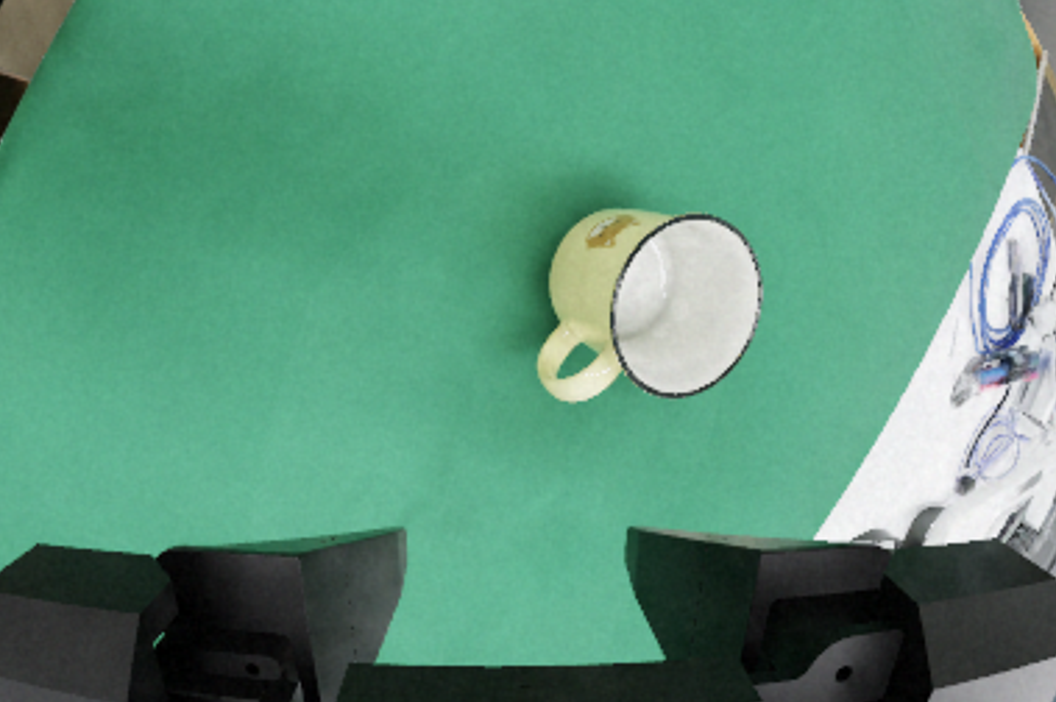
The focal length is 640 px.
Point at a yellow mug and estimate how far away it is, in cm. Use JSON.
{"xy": [606, 299], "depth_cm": 30.2}
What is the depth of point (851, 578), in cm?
9.9
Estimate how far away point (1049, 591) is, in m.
0.07
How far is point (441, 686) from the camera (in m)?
0.07
